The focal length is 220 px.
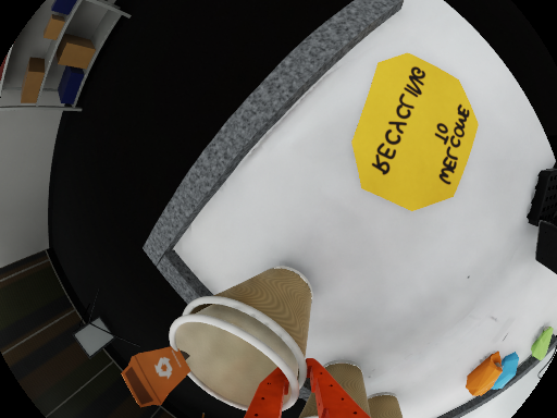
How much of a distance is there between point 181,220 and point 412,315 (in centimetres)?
25.7

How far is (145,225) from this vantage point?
1251mm

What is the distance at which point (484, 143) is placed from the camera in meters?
0.122

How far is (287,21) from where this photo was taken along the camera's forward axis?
748 millimetres

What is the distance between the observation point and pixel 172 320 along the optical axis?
1.407 m

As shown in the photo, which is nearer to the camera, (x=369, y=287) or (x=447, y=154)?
(x=447, y=154)

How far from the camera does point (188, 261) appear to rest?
0.774ft

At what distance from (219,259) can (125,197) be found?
1.470 m

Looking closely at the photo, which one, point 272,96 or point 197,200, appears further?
point 197,200

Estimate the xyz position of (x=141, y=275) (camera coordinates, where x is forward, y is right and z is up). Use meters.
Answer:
(1.395, -1.067, -0.523)

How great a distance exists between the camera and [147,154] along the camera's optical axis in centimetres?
112.5

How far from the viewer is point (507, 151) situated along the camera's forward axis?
0.373ft

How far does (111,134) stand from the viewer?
3.971 ft

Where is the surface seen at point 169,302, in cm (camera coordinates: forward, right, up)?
(135.6, -81.1, -69.0)

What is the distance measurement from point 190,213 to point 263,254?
8.1 cm

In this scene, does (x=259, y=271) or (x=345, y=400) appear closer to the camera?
(x=345, y=400)

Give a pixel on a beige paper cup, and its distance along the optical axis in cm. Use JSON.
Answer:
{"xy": [282, 306], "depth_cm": 11.4}

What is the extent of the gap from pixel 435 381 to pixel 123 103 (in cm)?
190.5

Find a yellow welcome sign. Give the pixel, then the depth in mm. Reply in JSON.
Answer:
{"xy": [413, 107], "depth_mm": 137}
